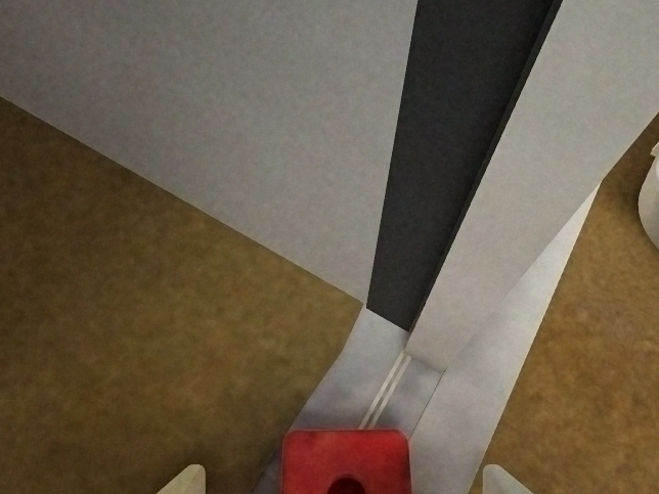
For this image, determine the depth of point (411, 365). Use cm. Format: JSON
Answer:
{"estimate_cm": 18.7}
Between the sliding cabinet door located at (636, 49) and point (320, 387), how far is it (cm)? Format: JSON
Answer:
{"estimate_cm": 15.1}
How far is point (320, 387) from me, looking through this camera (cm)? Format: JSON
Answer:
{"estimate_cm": 18.4}
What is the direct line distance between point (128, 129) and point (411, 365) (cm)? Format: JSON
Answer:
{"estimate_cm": 13.0}
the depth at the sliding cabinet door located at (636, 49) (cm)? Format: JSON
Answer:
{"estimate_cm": 5.5}
